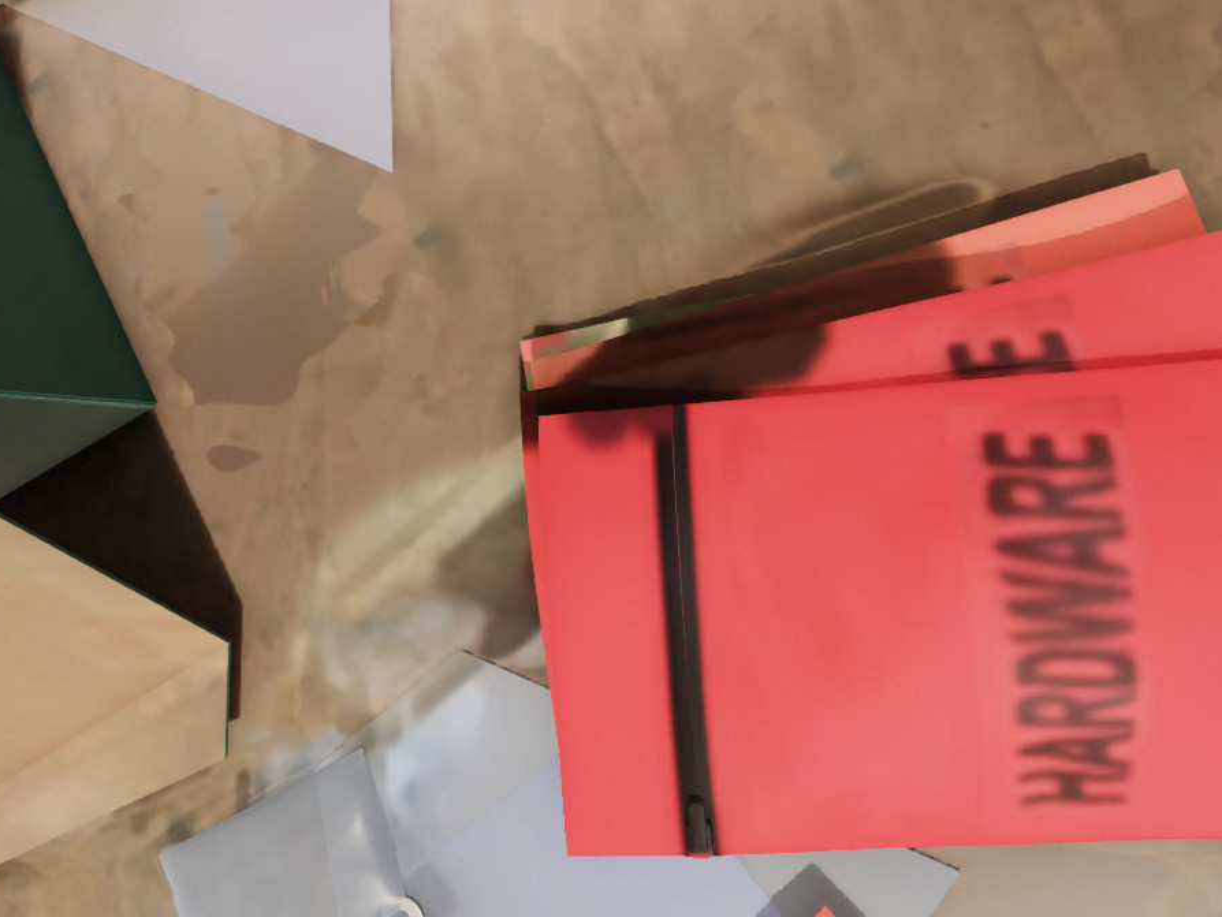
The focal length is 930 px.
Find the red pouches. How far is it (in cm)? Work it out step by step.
Position in the image: (1054, 569)
Endpoints: (935, 382), (971, 845)
Apparent span = sqrt((971 - 935)^2 + (845 - 382)^2) = 464 px
Actual span ≈ 11.7 cm
Distance = focal length * actual span / apparent span = 930 * 11.7 / 464 = 23.5 cm
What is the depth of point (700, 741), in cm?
24.0
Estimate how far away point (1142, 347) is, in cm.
24.3
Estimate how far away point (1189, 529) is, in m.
0.225
